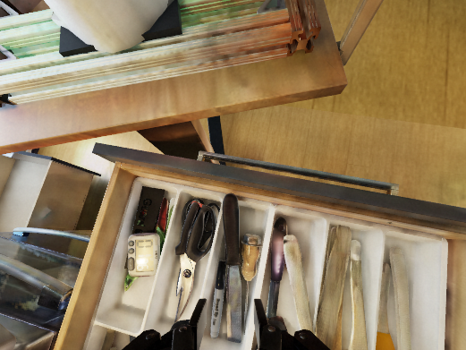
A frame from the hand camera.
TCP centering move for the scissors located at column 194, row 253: 7.4 centimetres left, 0.6 centimetres up
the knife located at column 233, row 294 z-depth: 31.2 centimetres
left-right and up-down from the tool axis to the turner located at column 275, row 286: 8.3 centimetres right, 5.6 centimetres down
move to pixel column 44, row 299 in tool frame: 38.3 centimetres left, 9.0 centimetres down, 19.1 centimetres forward
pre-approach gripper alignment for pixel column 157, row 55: 9.9 centimetres left, 29.8 centimetres up
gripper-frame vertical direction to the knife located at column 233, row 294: down
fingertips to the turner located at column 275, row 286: 19.8 centimetres
